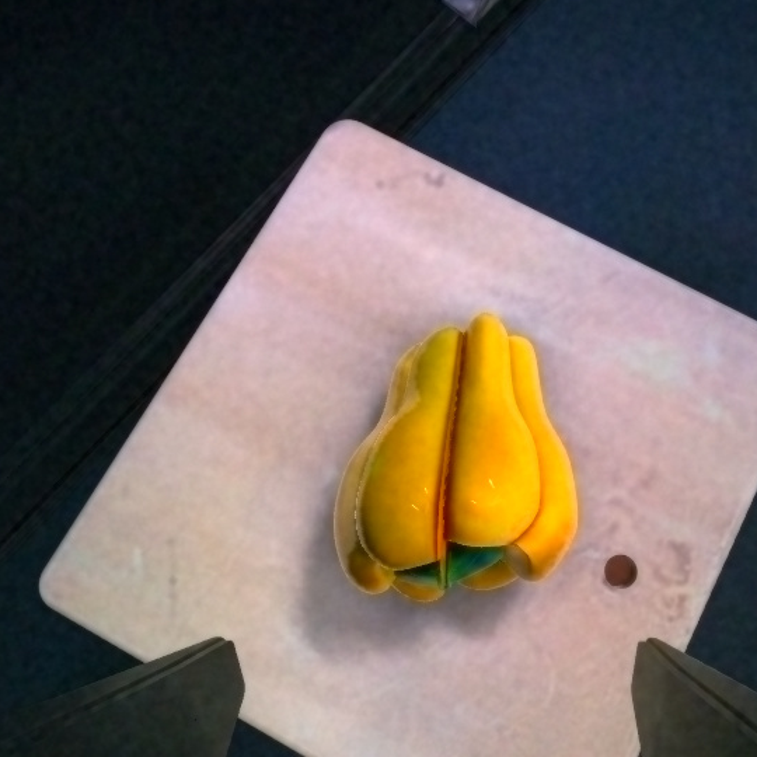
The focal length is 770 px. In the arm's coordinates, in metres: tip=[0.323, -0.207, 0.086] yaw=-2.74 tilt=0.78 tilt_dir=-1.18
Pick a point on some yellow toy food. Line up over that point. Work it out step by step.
Yellow toy food: pixel (494, 452)
Going straight down, the gripper lands at: (456, 604)
Gap right in the image ≈ 0.009 m
Gap up in the image ≈ 0.033 m
Image right, in the arm's axes = (cos(yaw), sin(yaw)) = (cos(-2.74), sin(-2.74)) = (-0.920, -0.391)
Image up, in the arm's axes = (-sin(yaw), cos(yaw)) = (0.391, -0.920)
Move = gap right * image right + gap up * image up = 0.009 * (-0.920, -0.391) + 0.033 * (0.391, -0.920) = (0.005, -0.034) m
New position = tip + move = (0.323, -0.207) + (0.005, -0.034) = (0.328, -0.241) m
Distance to move = sqrt(0.005^2 + (-0.034)^2) = 0.034 m
Lined up to begin with (within 0.02 m)? 0.034 >= 0.02, so no
